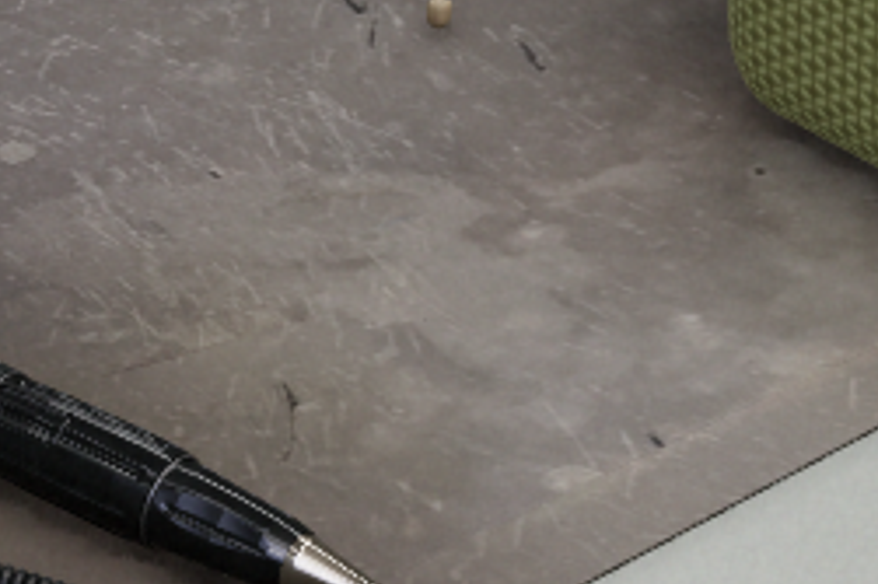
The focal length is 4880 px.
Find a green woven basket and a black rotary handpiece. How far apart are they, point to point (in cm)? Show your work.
Green woven basket: pixel (865, 19), depth ≈ 133.3 cm
Black rotary handpiece: pixel (8, 435), depth ≈ 121.4 cm
Offset across the image ≈ 25.8 cm
Depth offset = 133.3 − 121.4 = 11.9 cm
Distance = √(offset across the image² + depth offset²) = √(25.8² + 11.9²) = 28.4 cm
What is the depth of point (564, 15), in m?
1.448
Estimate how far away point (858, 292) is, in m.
1.320
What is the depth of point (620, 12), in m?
1.451
